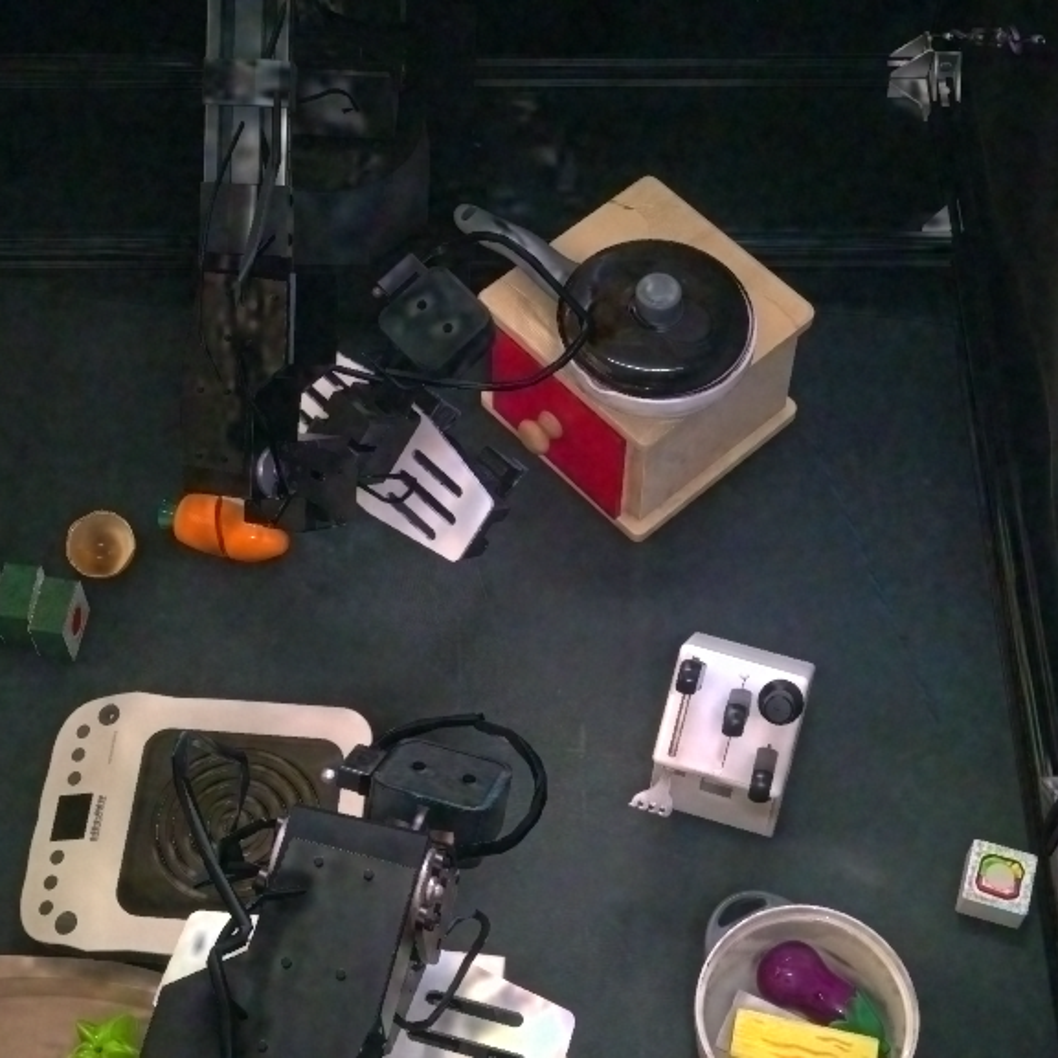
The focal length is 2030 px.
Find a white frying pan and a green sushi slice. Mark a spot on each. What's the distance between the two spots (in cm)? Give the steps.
White frying pan: at (702, 403), depth ≈ 115.8 cm
Green sushi slice: at (17, 599), depth ≈ 119.5 cm
Difference across the image ≈ 41.6 cm
Depth difference = 119.5 - 115.8 = 3.7 cm
Total distance = √(difference across the image² + depth difference²) = √(41.6² + 3.7²) = 41.8 cm
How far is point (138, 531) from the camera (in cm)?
126.4
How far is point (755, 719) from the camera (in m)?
1.07
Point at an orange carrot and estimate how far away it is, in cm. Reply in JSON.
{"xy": [202, 526], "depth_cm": 123.0}
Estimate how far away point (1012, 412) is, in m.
1.39
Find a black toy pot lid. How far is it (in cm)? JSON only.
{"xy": [698, 331], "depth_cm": 116.5}
